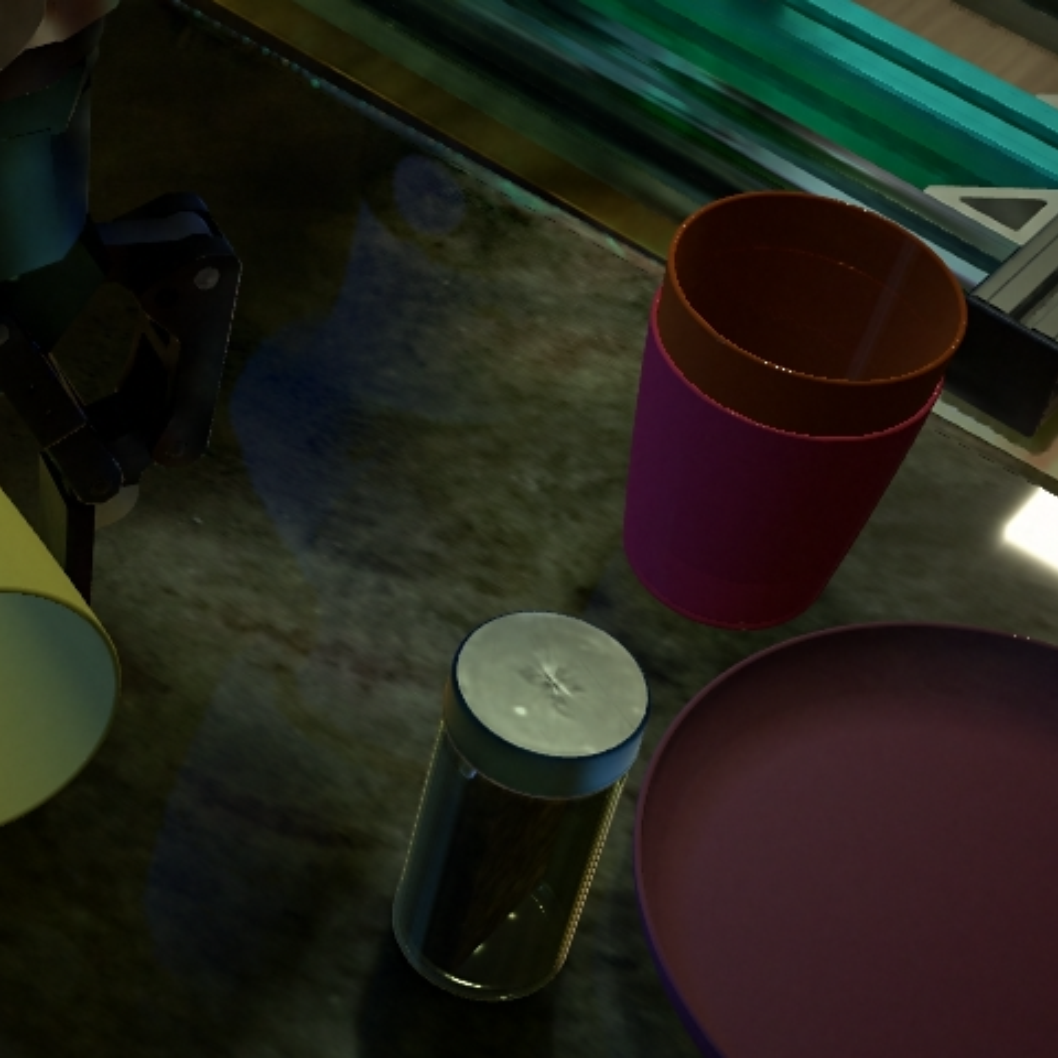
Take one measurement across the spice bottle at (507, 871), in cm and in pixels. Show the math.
True size ~ 4.3 cm
Edges: (408, 842), (586, 895)
Apparent size = sqrt((586 - 408)**2 + (895 - 842)**2) = 186 px
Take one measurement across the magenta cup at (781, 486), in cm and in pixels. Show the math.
True size ~ 6.5 cm
Edges: (633, 436), (870, 517)
Apparent size = sqrt((870 - 633)**2 + (517 - 436)**2) = 250 px
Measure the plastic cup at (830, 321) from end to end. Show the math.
True size ~ 7.7 cm
Edges: (666, 267), (949, 361)
Apparent size = sqrt((949 - 666)**2 + (361 - 267)**2) = 298 px
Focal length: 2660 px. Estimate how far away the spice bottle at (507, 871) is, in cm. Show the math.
Depth = focal length * true size / apparent size = 2660 * 4.3 / 186 = 61.5 cm
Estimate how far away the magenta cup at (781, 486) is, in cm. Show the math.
Depth = focal length * true size / apparent size = 2660 * 6.5 / 250 = 69.2 cm
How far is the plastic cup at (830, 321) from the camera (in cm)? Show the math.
Depth = focal length * true size / apparent size = 2660 * 7.7 / 298 = 68.7 cm
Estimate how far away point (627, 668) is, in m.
0.587
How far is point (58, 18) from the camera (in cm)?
49.6
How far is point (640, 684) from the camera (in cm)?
58.4
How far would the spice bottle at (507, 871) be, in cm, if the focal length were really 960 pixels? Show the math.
Depth = focal length * true size / apparent size = 960 * 4.3 / 186 = 22.2 cm
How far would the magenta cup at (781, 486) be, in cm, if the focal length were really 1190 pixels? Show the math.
Depth = focal length * true size / apparent size = 1190 * 6.5 / 250 = 30.9 cm
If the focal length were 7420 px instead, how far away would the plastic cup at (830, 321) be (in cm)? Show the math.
Depth = focal length * true size / apparent size = 7420 * 7.7 / 298 = 191.7 cm
